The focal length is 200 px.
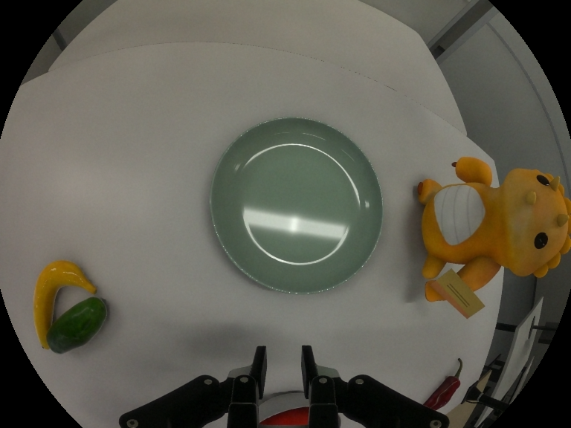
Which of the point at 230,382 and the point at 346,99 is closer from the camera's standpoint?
the point at 230,382

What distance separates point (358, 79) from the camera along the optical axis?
300mm

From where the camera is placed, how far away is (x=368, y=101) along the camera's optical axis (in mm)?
293

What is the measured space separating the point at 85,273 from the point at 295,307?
0.276 meters

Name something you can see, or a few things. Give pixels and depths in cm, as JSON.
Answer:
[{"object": "green cucumber", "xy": [88, 311], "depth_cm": 13.2}, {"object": "green plate", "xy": [309, 232], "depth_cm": 22.9}, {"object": "yellow banana", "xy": [63, 272], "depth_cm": 13.3}, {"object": "yellow dinosaur plush toy", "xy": [452, 219], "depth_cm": 18.2}]

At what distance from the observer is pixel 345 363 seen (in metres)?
0.214

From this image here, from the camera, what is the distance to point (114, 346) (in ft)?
0.508

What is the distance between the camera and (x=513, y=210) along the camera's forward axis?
0.104 meters

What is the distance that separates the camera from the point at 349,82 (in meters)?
0.293

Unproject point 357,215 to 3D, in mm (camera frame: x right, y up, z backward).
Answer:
(91, -2, -245)

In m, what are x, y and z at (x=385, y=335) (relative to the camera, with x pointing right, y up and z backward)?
(0.144, -0.175, -0.232)

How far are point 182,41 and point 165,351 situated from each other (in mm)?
485

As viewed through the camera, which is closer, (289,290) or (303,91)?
(289,290)

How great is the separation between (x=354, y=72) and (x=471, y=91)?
0.884 meters

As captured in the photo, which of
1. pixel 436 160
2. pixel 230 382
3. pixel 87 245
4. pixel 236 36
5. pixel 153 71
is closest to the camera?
pixel 230 382

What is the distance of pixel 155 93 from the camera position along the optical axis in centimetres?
21.8

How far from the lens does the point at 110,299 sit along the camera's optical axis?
0.549 feet

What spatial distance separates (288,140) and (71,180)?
323 millimetres
